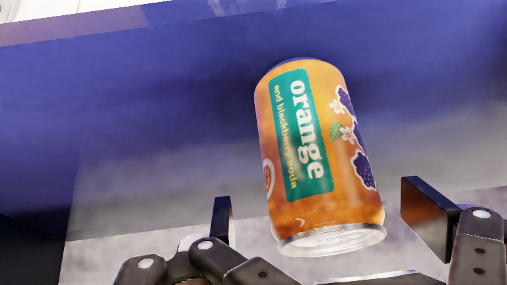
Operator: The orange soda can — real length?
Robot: Looks like 11.2 cm.
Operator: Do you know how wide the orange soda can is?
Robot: That'd be about 5.4 cm.
